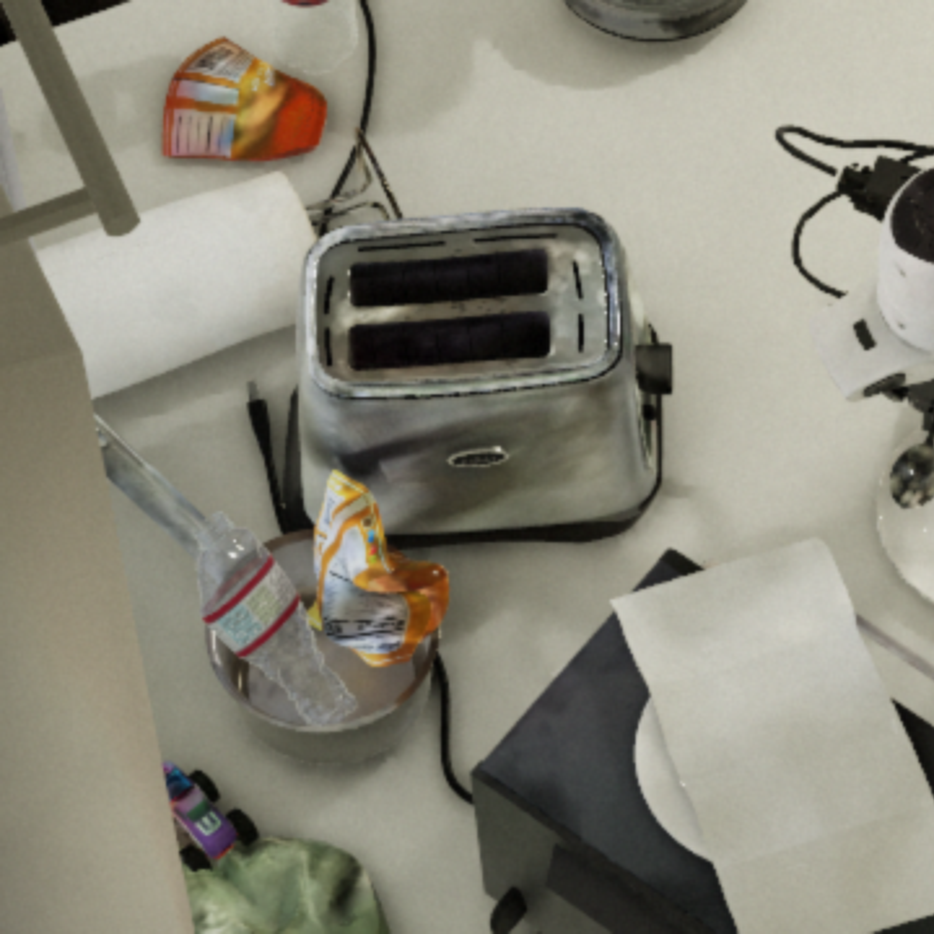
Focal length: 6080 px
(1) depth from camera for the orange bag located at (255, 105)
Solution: about 14.4 ft
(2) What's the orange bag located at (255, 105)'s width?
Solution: about 0.4 ft
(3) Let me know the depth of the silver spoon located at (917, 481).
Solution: about 13.8 ft
